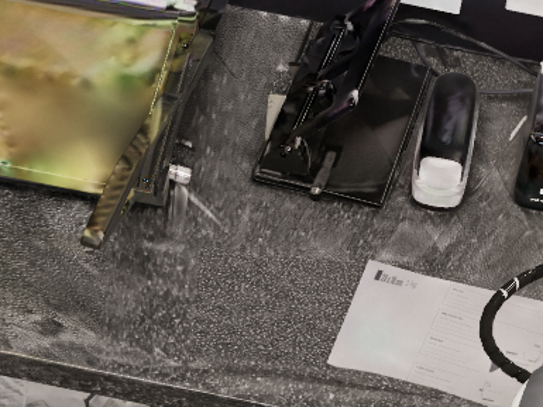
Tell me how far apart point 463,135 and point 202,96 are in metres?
0.311

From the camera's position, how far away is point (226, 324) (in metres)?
3.549

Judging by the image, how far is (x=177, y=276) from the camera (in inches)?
141.53

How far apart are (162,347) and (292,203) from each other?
0.879ft

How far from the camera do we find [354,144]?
147.87 inches

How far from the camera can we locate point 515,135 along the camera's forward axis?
3.809 meters

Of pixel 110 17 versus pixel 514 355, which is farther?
pixel 110 17

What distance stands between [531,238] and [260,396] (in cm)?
39.3

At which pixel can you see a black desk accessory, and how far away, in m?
(360, 106), 3.802 m

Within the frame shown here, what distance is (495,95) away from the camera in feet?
12.656

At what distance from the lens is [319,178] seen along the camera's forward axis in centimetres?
371.0

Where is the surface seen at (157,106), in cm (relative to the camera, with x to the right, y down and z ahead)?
(-12.4, -10.6, 370.2)

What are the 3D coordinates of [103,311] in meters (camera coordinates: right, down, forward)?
(-0.174, 0.113, 3.547)

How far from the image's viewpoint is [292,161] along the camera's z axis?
12.084 feet

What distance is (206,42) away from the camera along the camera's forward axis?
3797mm

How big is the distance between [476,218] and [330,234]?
164 mm
